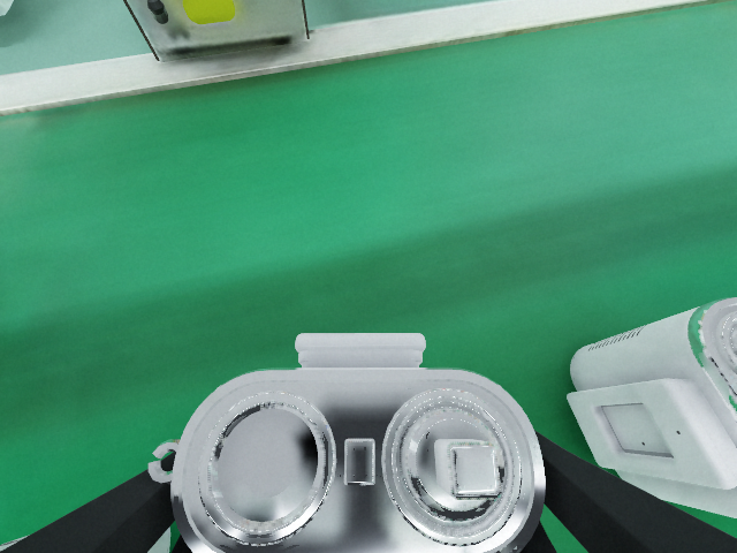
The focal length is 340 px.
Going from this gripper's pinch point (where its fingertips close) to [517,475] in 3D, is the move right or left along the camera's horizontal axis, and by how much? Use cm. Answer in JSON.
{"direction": "right", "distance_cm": 3.1}

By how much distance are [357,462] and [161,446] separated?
1.57 inches

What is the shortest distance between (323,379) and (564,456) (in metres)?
0.053

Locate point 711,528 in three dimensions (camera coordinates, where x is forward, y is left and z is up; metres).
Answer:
(0.049, -0.050, -0.037)

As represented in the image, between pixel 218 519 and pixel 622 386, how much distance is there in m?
0.149

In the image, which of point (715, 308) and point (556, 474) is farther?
point (715, 308)

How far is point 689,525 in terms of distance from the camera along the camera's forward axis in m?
0.050

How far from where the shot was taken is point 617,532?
1.98 inches

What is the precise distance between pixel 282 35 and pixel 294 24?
0.012 metres

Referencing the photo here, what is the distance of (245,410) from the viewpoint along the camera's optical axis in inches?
2.71

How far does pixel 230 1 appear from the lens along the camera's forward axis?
0.245 meters

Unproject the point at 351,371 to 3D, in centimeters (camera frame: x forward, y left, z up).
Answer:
(7.3, 0.4, -2.1)

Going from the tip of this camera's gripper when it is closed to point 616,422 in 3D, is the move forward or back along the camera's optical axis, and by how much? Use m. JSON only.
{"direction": "forward", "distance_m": 0.040}

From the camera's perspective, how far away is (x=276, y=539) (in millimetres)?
60

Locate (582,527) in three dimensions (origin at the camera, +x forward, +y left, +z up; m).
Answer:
(0.058, -0.037, -0.043)

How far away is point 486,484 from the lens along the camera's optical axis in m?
0.051

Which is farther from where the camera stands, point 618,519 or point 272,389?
point 272,389

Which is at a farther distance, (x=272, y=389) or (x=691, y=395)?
(x=691, y=395)

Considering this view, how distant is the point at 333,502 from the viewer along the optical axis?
0.064 metres

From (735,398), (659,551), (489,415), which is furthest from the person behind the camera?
(735,398)

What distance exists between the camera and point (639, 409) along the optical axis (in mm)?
134

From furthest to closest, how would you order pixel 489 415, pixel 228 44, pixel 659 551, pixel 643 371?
1. pixel 228 44
2. pixel 643 371
3. pixel 489 415
4. pixel 659 551

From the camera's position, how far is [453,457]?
52 millimetres

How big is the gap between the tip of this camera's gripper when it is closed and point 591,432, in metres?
0.122

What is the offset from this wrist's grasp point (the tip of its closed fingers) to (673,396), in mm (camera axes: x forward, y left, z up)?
(7, -106, 5)

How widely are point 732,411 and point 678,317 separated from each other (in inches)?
1.34
